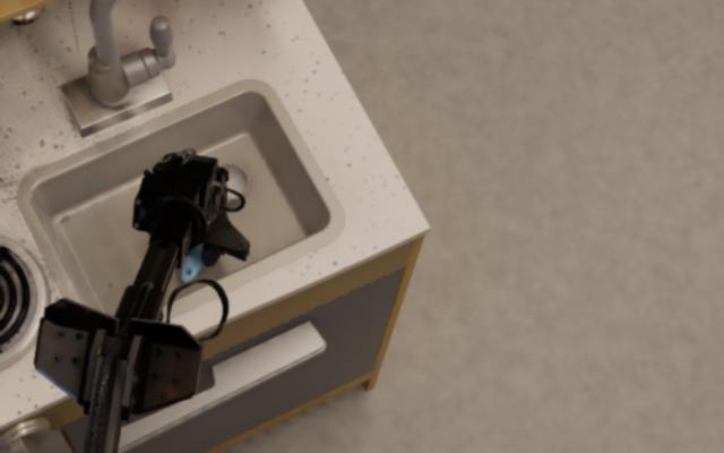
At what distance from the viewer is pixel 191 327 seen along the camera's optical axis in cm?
121.0

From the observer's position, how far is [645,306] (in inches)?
74.77

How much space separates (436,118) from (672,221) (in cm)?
37.4

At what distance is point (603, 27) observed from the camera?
206.0cm

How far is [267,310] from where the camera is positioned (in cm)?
125.7

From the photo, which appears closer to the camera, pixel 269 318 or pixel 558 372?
pixel 269 318

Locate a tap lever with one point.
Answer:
(158,35)

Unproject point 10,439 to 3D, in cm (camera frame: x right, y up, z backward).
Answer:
(-31.0, -18.8, -119.1)

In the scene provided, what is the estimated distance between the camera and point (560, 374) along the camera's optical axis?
6.080 ft

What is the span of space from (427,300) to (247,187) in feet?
2.03

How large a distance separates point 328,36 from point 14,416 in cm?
99.2

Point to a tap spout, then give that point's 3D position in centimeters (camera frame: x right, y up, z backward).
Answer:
(103, 40), at (-22.4, 16.1, -116.9)

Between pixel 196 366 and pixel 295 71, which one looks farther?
pixel 295 71

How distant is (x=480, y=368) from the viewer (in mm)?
1847

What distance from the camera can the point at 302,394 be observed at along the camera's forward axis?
1.65 meters

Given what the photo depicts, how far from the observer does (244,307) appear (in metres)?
1.22

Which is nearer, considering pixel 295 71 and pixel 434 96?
pixel 295 71

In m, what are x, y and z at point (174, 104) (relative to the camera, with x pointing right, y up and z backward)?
(-0.179, 0.116, -1.289)

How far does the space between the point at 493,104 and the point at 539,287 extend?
28.8 centimetres
